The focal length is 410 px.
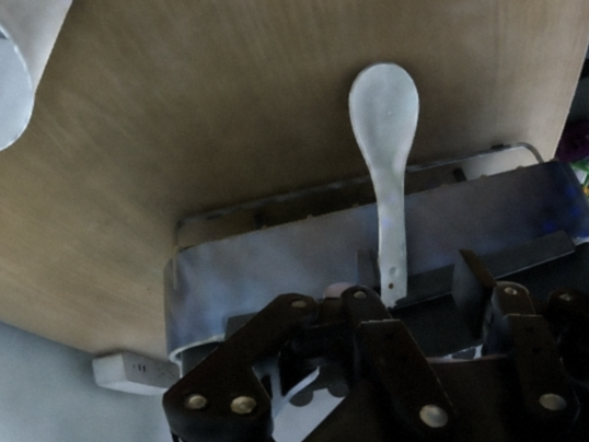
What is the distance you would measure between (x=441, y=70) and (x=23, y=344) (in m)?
0.678

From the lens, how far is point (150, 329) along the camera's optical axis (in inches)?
22.59

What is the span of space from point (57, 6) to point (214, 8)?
8.1cm

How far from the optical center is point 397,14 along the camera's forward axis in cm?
19.8

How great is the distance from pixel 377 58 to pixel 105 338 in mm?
577

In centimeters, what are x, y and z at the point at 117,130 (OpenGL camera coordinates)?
(-11.2, 5.5, -23.8)

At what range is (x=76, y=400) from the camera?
0.605m

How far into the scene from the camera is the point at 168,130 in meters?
0.247

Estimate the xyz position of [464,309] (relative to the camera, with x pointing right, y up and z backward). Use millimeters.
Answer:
(65, -35, -146)

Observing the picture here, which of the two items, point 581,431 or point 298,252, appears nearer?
point 581,431

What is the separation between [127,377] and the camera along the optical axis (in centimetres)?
62.8

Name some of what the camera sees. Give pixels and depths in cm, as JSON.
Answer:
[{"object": "dish rack", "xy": [258, 276], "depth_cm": 23.7}, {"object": "white power strip", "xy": [147, 372], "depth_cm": 68.8}, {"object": "container", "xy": [588, 177], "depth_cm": 60.3}, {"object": "white spoon", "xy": [388, 86], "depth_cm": 23.6}]

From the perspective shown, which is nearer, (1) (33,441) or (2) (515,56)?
(2) (515,56)

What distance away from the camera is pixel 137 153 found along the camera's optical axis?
259mm

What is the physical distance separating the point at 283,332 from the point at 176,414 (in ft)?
0.125

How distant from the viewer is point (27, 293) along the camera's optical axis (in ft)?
1.366

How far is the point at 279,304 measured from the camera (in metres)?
0.118

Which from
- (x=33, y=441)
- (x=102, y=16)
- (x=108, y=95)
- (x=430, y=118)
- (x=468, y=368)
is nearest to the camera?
(x=468, y=368)
